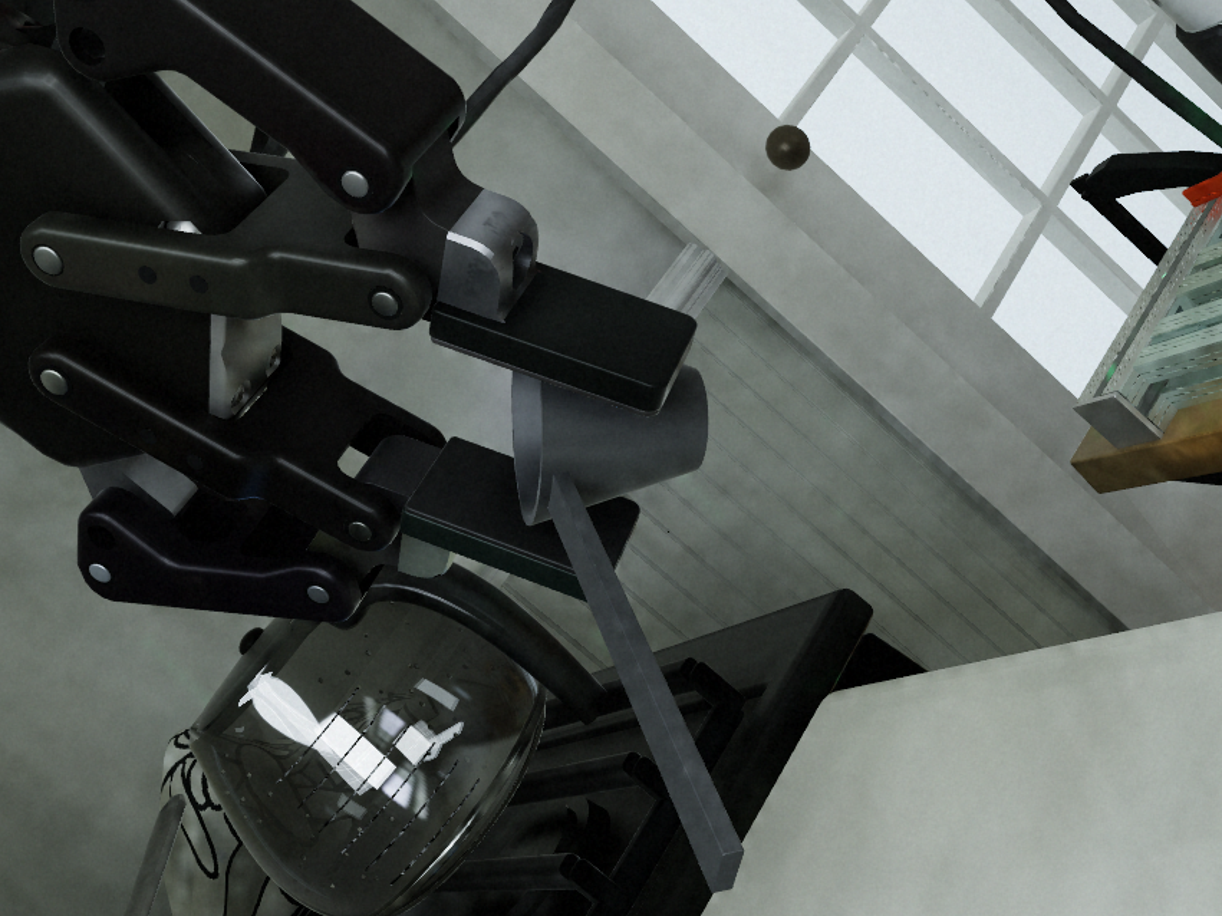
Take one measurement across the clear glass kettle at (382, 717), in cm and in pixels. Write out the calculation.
Physical size ≈ 16.8 cm
Endpoints: (254, 857), (500, 590)
Apparent size = √((500 - 254)² + (857 - 590)²) = 363 px
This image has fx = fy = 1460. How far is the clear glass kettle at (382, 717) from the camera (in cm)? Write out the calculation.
Distance from the camera = focal length · physical size / apparent size = 1460 · 16.8 / 363 = 67.6 cm
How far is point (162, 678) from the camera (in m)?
1.290
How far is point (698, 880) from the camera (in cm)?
56.5
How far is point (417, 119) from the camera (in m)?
0.215
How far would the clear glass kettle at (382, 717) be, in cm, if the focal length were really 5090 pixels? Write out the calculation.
Distance from the camera = focal length · physical size / apparent size = 5090 · 16.8 / 363 = 235.6 cm
